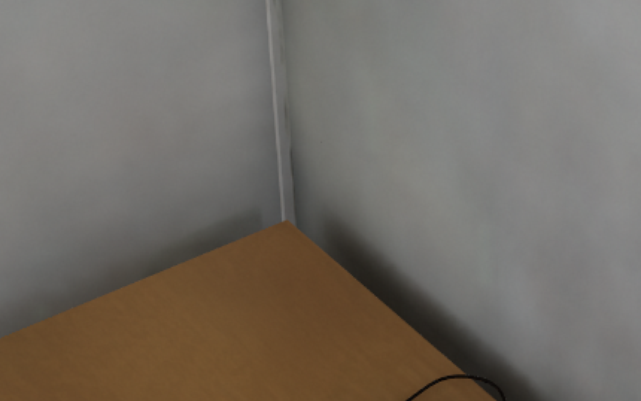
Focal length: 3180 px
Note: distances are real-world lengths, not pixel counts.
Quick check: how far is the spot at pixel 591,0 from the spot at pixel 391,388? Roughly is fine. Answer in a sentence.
The distance is about 52 cm.
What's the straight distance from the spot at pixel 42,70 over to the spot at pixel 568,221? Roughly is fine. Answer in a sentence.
They're about 58 cm apart.
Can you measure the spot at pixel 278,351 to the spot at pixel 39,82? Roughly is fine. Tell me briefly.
~36 cm
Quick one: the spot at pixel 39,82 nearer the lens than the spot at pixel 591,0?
no
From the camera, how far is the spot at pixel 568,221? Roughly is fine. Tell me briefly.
Depth: 291 cm.
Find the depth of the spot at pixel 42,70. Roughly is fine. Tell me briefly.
Estimated at 316 cm.
